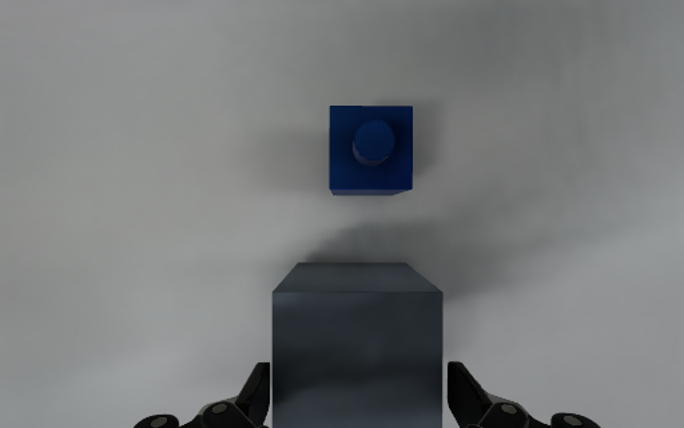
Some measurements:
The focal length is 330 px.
* **farther of point (x=624, y=46) and the blue block at (x=372, y=139):** point (x=624, y=46)
* **camera range to point (x=484, y=155):** 245 millimetres
* **line length the blue block at (x=372, y=139) to point (x=348, y=238):** 104 millimetres
* **nearest to cam (point (x=348, y=238)|point (x=420, y=424)):** point (x=420, y=424)
* **point (x=624, y=46) distance from point (x=143, y=230):** 383 millimetres
* **point (x=143, y=230) z-depth:** 245 millimetres
* **camera-to-point (x=59, y=169) distance:** 245 millimetres
* **spatial distance point (x=92, y=166) to point (x=484, y=155):** 291 millimetres
